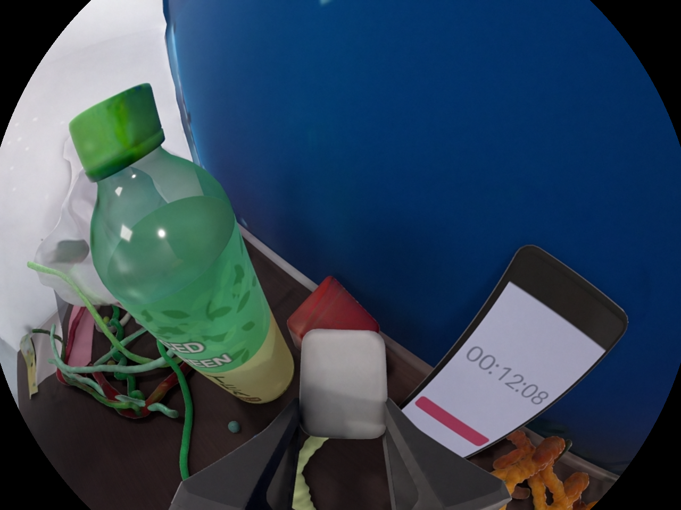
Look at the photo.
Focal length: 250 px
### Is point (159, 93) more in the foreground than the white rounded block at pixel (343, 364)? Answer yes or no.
no

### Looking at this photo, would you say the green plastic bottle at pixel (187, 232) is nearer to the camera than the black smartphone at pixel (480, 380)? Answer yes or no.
yes

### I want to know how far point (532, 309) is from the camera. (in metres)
0.086 m

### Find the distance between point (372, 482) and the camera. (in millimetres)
124 mm

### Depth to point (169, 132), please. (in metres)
0.263 m

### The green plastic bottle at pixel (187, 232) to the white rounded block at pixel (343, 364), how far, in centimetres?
8.7 cm

